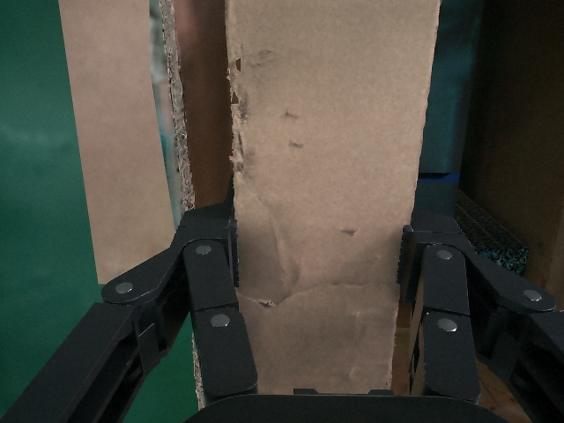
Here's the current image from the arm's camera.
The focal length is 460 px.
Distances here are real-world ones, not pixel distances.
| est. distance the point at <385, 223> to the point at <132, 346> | 7 centimetres. |
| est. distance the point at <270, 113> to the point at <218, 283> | 5 centimetres. |
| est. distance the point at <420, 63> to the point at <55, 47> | 118 centimetres. |
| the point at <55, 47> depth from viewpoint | 109 centimetres. |
